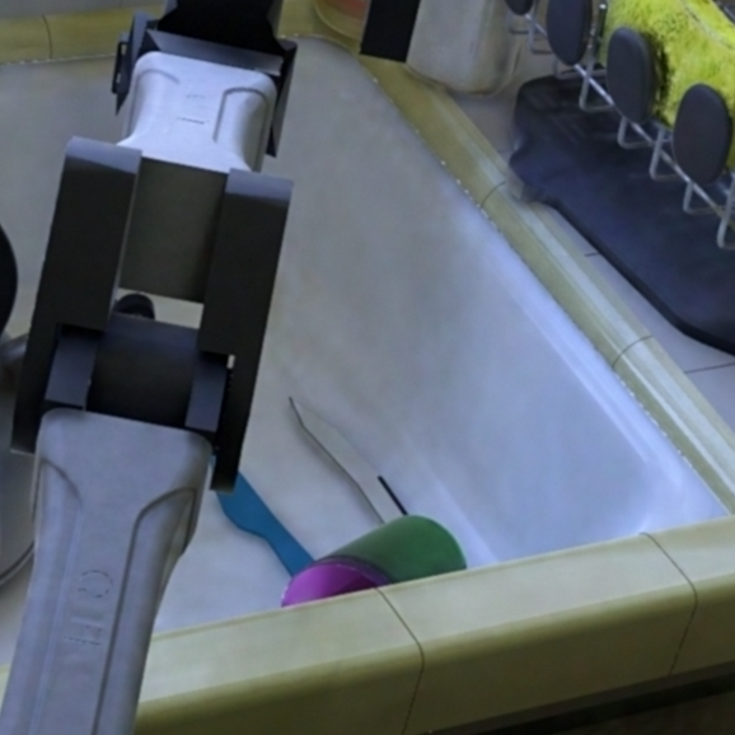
[request] Pick the farther one: the spot at (x=118, y=359) or the spot at (x=240, y=17).
[reply] The spot at (x=240, y=17).
[request] What is the direct line distance between the spot at (x=181, y=251) and the spot at (x=85, y=453)? Roughly is fine.
[reply] 11 cm.
[request] Compute the depth of the spot at (x=85, y=453) in camera coordinates. Roughly is fine.
[reply] 101 cm.
[request] I need to know: is the spot at (x=48, y=303) nearer the camera than the spot at (x=370, y=15) is?
[reply] Yes.
[request] Give me the direct distance from the spot at (x=48, y=303) to the spot at (x=370, y=15). Roughly is fine.
[reply] 40 cm.
